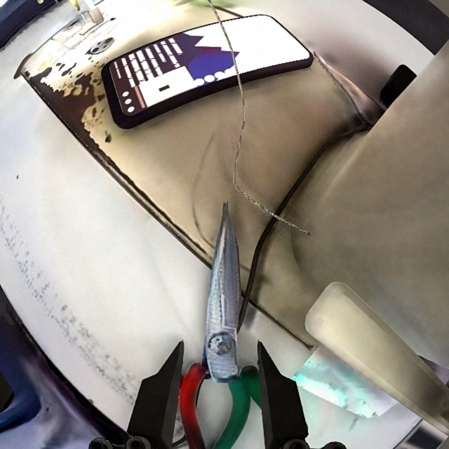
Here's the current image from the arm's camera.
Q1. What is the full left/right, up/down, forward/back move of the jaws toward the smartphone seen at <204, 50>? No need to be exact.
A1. 0 inches left, 7 inches up and 3 inches forward

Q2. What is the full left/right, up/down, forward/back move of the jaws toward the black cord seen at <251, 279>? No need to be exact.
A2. 1 inch right, 1 inch up and 1 inch forward

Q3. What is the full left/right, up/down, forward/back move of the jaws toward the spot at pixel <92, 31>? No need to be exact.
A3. 6 inches left, 10 inches up and 5 inches forward

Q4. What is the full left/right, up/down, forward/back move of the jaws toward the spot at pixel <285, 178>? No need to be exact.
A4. 2 inches right, 3 inches up and 2 inches forward

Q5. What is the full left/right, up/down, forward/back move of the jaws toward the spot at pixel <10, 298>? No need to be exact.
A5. 7 inches left, 0 inches up and 0 inches forward

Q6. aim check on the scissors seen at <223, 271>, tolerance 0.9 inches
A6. nope

